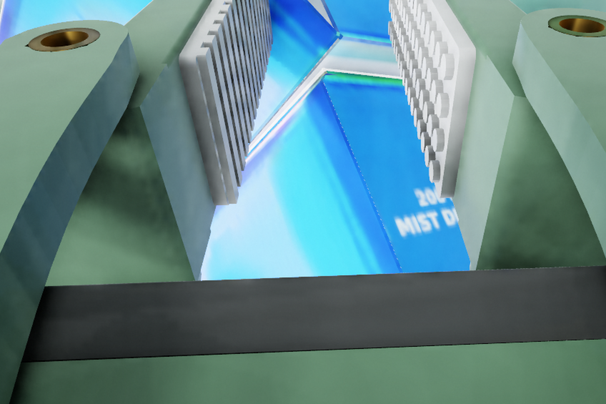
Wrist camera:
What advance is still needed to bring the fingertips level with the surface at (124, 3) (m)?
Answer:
0.022 m.
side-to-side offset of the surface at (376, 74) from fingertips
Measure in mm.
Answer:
13 mm to the right.
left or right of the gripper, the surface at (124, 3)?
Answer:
Left.
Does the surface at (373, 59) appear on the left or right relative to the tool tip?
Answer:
Right.
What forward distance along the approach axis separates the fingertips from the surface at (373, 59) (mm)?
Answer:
8 mm.
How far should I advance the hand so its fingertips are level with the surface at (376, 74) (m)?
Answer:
0.014 m.
